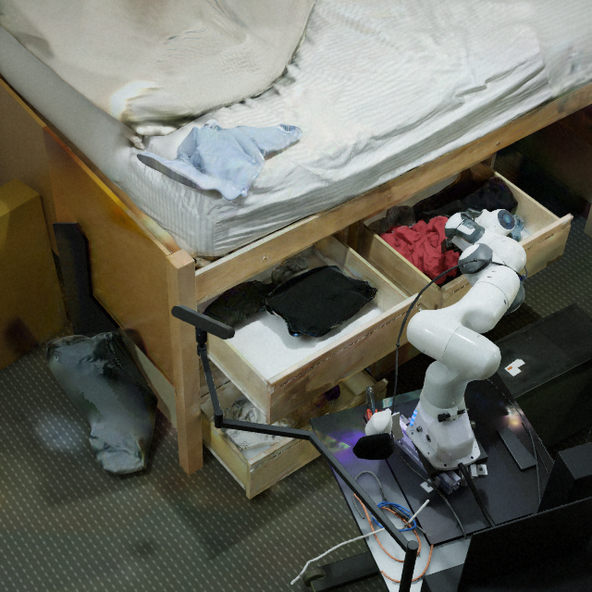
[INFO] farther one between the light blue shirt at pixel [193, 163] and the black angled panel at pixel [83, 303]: The black angled panel.
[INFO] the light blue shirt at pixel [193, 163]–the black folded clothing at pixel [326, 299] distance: 0.73 metres.
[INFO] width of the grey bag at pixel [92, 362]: 0.27 metres.
